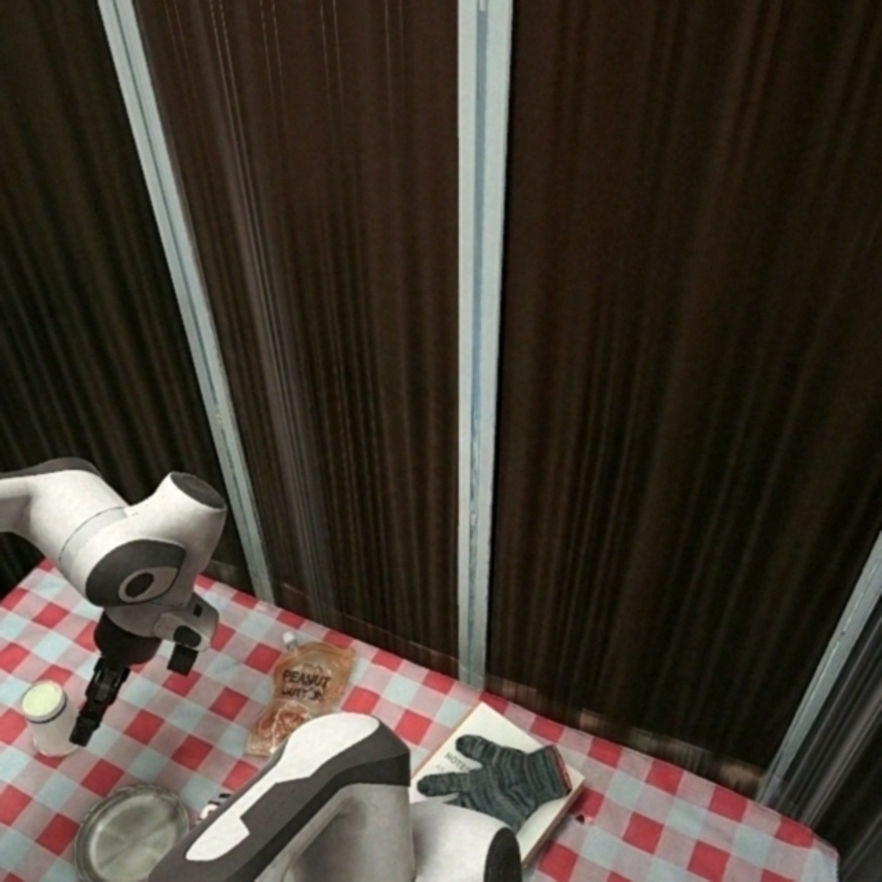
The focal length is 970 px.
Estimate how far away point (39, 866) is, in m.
1.178
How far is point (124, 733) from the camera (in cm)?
130.0
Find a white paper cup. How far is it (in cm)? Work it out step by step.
Pixel: (55, 717)
Edge pixels: (39, 682), (67, 753)
Span in the image = √((67 - 39)² + (753 - 682)²) = 76 px
True span ≈ 10.4 cm
Depth = focal length × true span / span in the image = 970 × 10.4 / 76 = 132.7 cm
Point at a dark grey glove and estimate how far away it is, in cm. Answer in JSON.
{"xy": [513, 797], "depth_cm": 118.4}
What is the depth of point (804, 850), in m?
1.178
